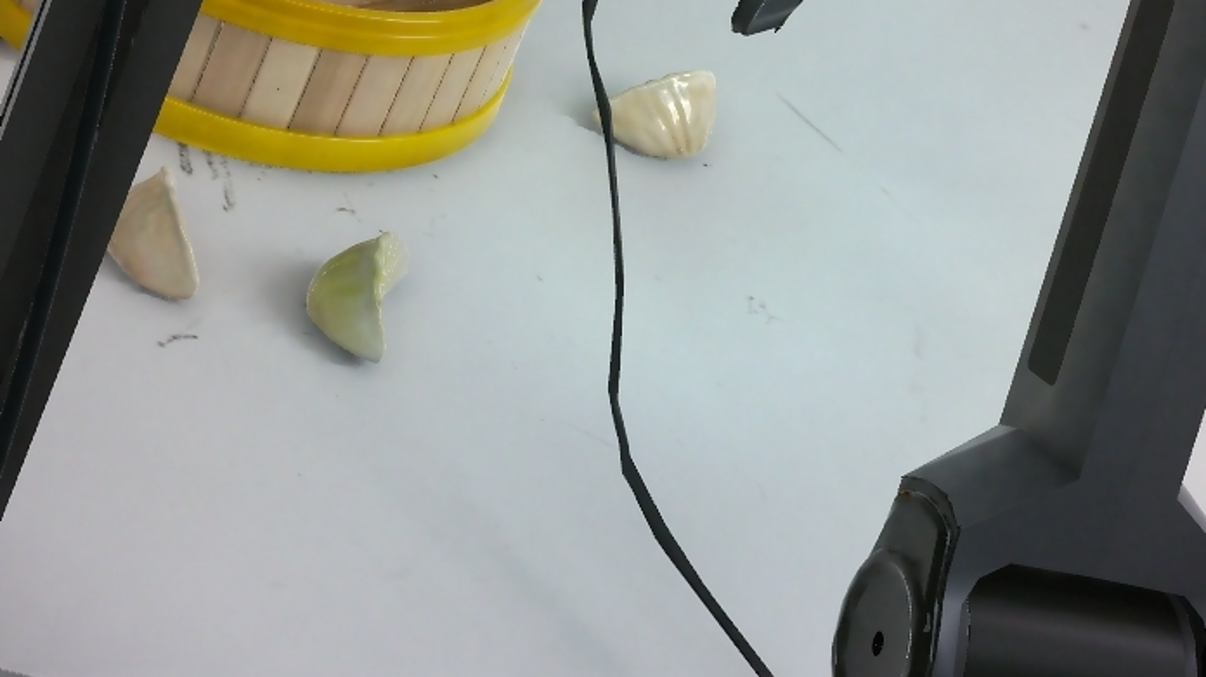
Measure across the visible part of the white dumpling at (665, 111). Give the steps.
Real size ≈ 3.2 cm
Edge pixels: (660, 77), (672, 158)
Apparent size = √((672 − 660)² + (158 − 77)²) = 82 px
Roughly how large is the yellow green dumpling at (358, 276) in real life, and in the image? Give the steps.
Real size ≈ 3.8 cm
Edge pixels: (339, 344), (369, 239)
Apparent size = √((369 − 339)² + (344 − 239)²) = 109 px
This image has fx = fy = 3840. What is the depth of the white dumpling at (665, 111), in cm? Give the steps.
Depth = focal length × real size ÷ apparent size = 3840 × 3.2 ÷ 82 = 149.9 cm
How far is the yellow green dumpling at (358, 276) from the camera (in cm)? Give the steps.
Depth = focal length × real size ÷ apparent size = 3840 × 3.8 ÷ 109 = 133.9 cm
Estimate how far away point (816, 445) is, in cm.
134.3
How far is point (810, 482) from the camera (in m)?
1.32
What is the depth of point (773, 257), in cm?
143.8
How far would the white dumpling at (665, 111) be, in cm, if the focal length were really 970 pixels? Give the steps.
Depth = focal length × real size ÷ apparent size = 970 × 3.2 ÷ 82 = 37.9 cm
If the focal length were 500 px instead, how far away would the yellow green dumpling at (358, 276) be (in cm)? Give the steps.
Depth = focal length × real size ÷ apparent size = 500 × 3.8 ÷ 109 = 17.4 cm
